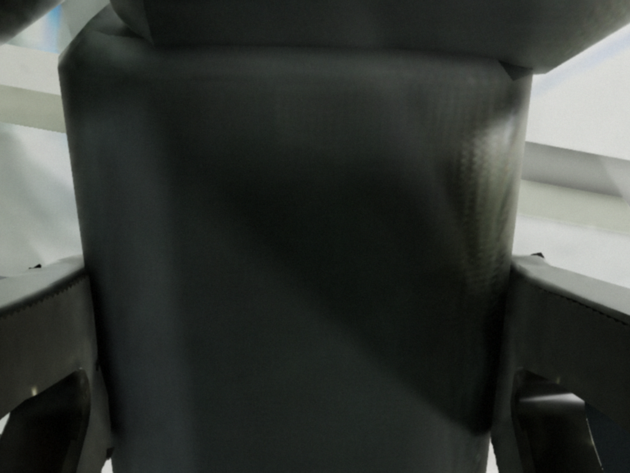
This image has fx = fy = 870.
- Looking at this photo, would you say the surface at x=526, y=240 is nearer to the camera than the surface at x=303, y=61? Reply YES or NO.
= NO
- Camera distance of the surface at x=203, y=398? [centimeters]
= 8.5
- How far from the camera would you say the surface at x=108, y=346 is? [centimeters]
= 8.5
- Is the surface at x=287, y=254 less than 4.2 cm from the camera? Reply YES or NO.
= NO
- Is the surface at x=495, y=273 at less than 20 cm from the camera? Reply YES or NO.
= YES
- how far away is the surface at x=500, y=216 from the camera in this shot
[centimeters]
= 7.9
- Straight-line distance, the surface at x=287, y=254 to the surface at x=500, y=216? [centimeters]
= 2.0
